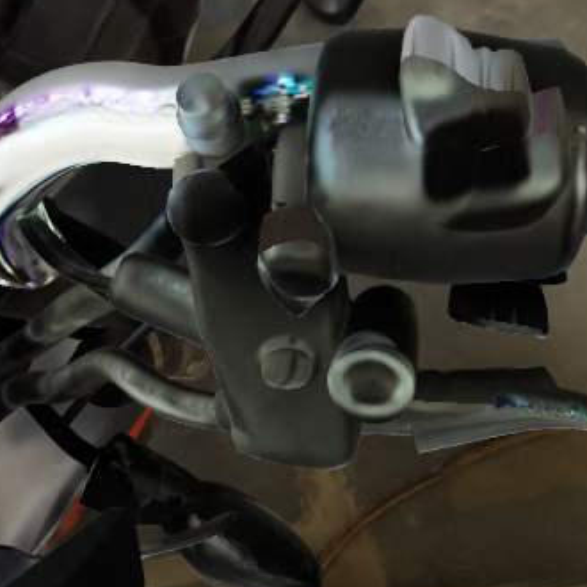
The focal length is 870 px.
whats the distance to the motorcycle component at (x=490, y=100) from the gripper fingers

8.2 cm

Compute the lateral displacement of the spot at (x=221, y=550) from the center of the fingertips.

left: 9.8 cm

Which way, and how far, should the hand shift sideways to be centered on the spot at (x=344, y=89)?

left: 1.4 cm

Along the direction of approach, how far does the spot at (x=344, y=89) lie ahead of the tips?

8.0 cm

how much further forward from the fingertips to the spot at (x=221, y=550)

27.6 cm

